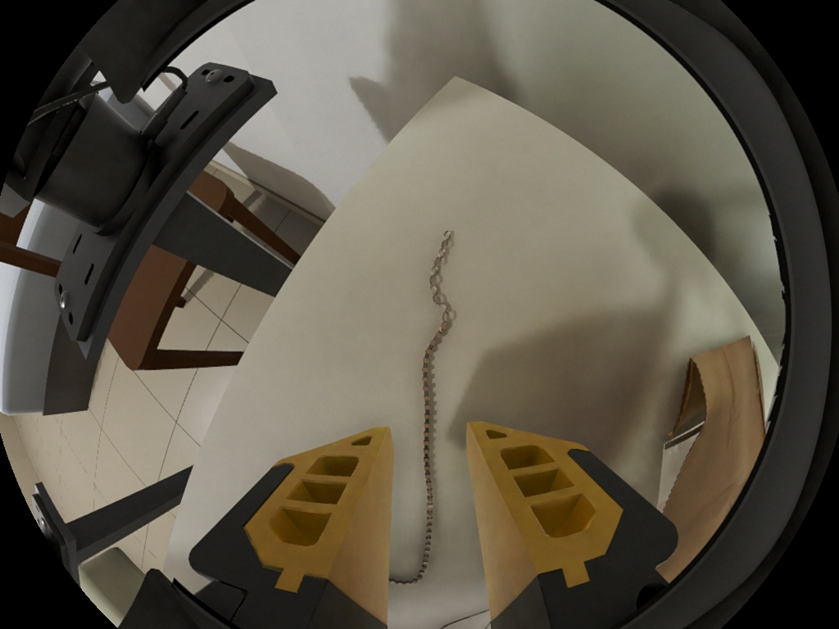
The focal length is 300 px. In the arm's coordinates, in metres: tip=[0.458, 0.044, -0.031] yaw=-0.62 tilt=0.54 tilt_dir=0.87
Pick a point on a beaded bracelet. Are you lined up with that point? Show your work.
Beaded bracelet: pixel (425, 450)
Going straight down, the gripper lands at: (423, 416)
Gap right in the picture ~ 0.000 m
Gap up in the picture ~ -0.015 m
Picture right, in the arm's axes = (cos(yaw), sin(yaw)) = (cos(-0.62), sin(-0.62)) = (0.814, -0.581)
Picture up, in the arm's axes = (-sin(yaw), cos(yaw)) = (0.581, 0.814)
Move = gap right * picture right + gap up * picture up = 0.000 * (0.814, -0.581) + (-0.015) * (0.581, 0.814) = (-0.009, -0.012) m
Goal = tip + move = (0.458, 0.044) + (-0.009, -0.012) = (0.449, 0.032) m
Length of the move = sqrt((-0.009)**2 + (-0.012)**2) = 0.015 m
Lined up (within 0.02 m)? 0.015 < 0.02, so yes
